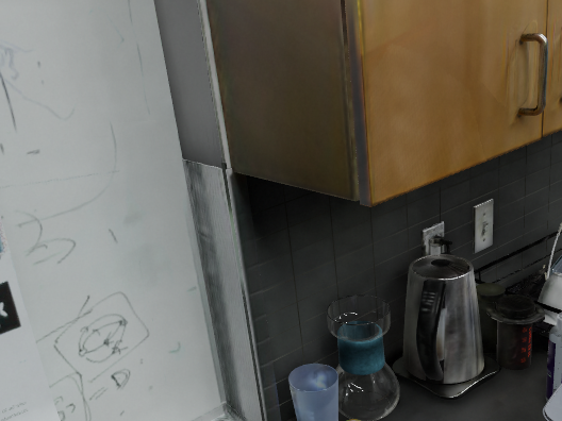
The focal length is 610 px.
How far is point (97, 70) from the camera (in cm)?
95.9
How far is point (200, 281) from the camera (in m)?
1.163
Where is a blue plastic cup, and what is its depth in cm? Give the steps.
Position in the image: (306, 380)
Edge pixels: (292, 402), (338, 402)
Size in the image = 338 - 292 = 46 px
Actual size ≈ 8.0 cm
Depth = focal length × actual size / size in the image = 610 × 8.0 / 46 = 106.1 cm
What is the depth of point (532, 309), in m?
1.164
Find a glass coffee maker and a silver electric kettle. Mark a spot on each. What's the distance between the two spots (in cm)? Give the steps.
Glass coffee maker: at (360, 341), depth ≈ 106.5 cm
Silver electric kettle: at (458, 339), depth ≈ 114.0 cm
Difference in the image plane ≈ 20.0 cm
Depth difference = 114.0 - 106.5 = 7.5 cm
Distance = √(difference in the image plane² + depth difference²) = √(20.0² + 7.5²) = 21.4 cm
